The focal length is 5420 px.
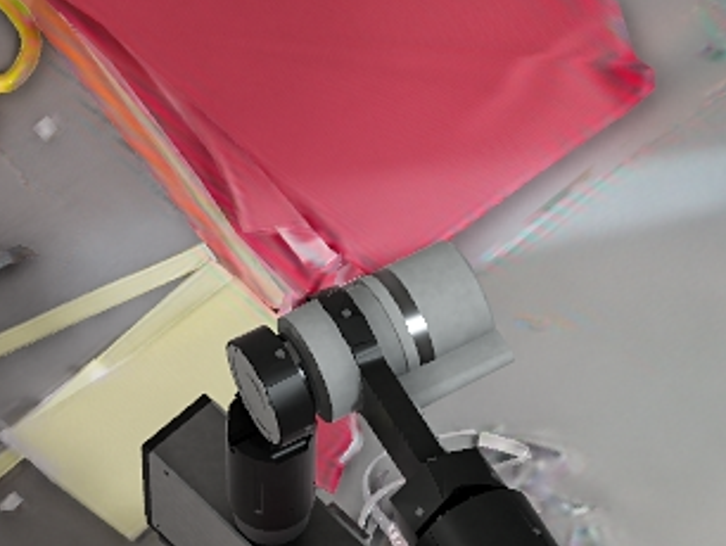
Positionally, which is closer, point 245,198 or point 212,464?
point 212,464

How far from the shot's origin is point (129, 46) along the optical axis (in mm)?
3027

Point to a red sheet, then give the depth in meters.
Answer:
(414, 1), 3.045 meters

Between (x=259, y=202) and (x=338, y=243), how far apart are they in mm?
51

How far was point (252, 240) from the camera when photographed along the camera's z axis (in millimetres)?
2971

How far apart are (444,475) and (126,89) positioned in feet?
1.998

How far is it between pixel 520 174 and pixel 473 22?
0.102m

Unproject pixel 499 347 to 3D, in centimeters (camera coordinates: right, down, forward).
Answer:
(6.4, 3.5, 253.6)

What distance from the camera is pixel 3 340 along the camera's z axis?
9.672 ft

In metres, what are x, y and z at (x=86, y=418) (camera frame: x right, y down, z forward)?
(-0.149, 0.079, 2.923)

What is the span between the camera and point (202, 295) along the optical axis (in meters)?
2.963

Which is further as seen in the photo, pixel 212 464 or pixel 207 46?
pixel 207 46

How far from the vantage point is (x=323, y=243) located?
2968 millimetres

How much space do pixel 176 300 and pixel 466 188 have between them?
0.172 meters

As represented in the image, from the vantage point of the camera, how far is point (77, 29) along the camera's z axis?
3.038 m

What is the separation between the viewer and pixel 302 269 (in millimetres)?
2962

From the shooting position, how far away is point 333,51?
3025mm
